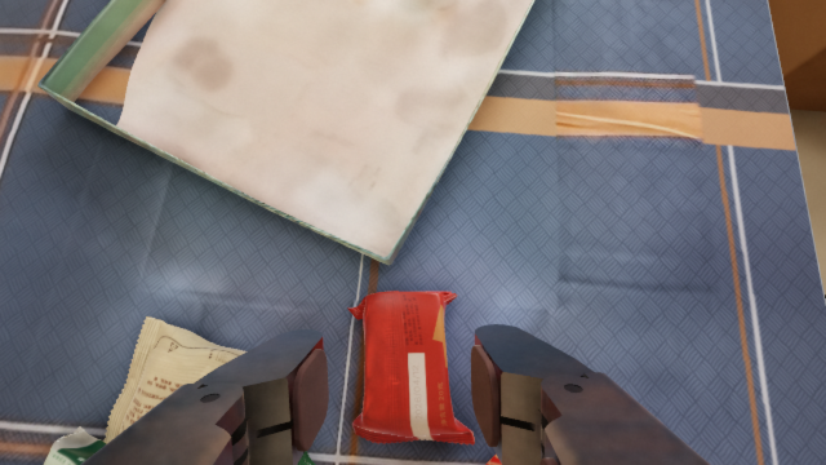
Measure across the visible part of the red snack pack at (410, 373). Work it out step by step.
True span ≈ 7.3 cm
Endpoints: (407, 292), (413, 440)
Span in pixels = √((413 − 407)² + (440 − 292)²) = 148 px
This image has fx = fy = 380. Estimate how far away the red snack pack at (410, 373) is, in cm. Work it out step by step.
Distance from the camera = focal length × true span ÷ span in pixels = 380 × 7.3 ÷ 148 = 18.7 cm
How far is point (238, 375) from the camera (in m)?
0.125
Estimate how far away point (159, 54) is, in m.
0.258
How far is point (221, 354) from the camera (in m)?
0.196
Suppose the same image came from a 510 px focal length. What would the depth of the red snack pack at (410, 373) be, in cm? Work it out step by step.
Distance from the camera = focal length × true span ÷ span in pixels = 510 × 7.3 ÷ 148 = 25.2 cm
